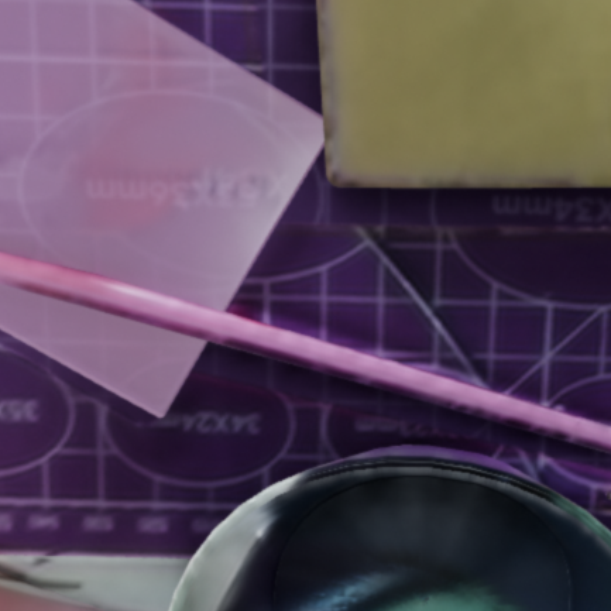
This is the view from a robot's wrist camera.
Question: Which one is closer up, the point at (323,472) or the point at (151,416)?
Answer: The point at (323,472).

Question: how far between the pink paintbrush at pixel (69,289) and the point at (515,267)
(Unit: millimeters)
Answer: About 77 millimeters.

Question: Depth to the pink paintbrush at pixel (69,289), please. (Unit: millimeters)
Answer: About 176 millimeters.

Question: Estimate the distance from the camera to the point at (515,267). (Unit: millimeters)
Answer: About 175 millimeters.

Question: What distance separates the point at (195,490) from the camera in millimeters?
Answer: About 194 millimeters.

